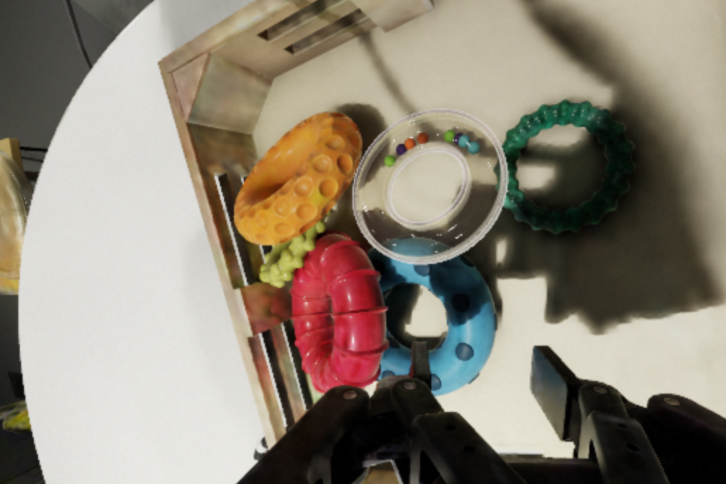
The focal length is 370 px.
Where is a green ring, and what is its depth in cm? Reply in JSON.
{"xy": [618, 154], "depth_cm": 17.1}
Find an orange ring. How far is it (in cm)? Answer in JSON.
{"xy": [288, 184], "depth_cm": 18.0}
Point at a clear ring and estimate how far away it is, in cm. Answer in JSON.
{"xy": [381, 155], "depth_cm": 19.8}
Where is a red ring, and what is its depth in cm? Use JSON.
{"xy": [336, 273], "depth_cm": 18.6}
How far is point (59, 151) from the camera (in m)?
0.352
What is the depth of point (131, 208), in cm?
32.7
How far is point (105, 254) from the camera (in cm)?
35.3
